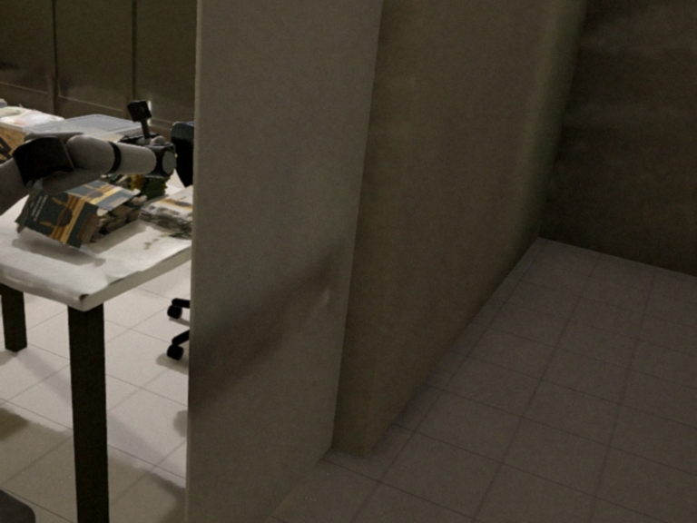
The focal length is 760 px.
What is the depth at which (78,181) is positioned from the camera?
1346mm

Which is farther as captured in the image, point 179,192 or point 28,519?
point 179,192

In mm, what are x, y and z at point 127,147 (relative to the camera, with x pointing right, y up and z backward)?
(-423, 218, -1460)

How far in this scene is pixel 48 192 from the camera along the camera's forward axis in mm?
1317

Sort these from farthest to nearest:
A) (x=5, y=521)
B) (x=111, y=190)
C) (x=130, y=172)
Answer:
(x=111, y=190) > (x=5, y=521) > (x=130, y=172)

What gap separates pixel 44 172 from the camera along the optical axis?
50.78 inches

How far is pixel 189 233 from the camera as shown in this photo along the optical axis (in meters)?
1.93

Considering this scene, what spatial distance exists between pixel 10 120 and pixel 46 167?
1110mm

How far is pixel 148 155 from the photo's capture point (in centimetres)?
151.4

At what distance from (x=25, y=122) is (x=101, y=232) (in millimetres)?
617

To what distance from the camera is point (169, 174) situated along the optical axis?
5.186 feet

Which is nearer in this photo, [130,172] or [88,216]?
[130,172]

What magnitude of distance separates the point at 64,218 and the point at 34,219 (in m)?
0.08

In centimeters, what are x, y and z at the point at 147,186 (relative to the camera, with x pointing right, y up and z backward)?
(-55.5, 20.7, -210.8)

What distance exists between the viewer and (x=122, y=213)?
1872mm

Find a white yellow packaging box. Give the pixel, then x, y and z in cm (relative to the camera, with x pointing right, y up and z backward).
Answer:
(176, 204), at (-44.9, 14.8, -199.4)

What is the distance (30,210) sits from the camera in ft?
5.85

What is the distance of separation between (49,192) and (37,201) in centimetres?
51.4
